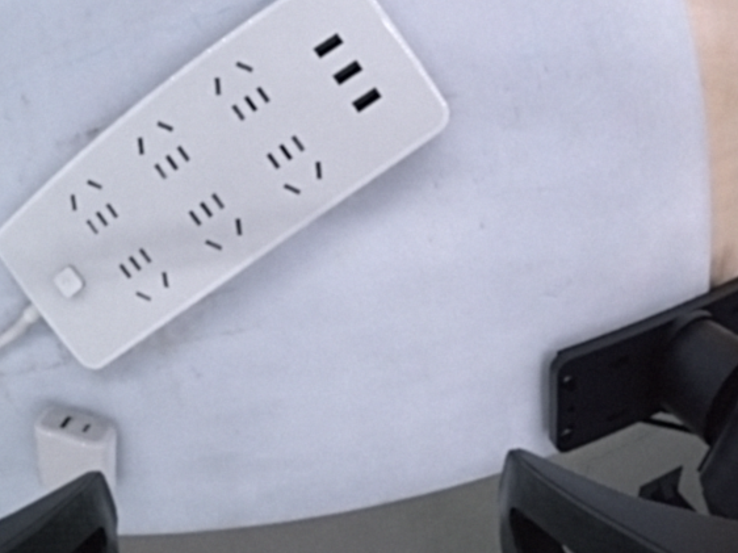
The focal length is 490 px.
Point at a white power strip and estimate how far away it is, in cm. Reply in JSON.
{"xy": [258, 125], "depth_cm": 20.1}
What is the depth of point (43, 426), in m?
0.238
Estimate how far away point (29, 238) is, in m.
0.210
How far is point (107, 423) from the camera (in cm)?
25.9
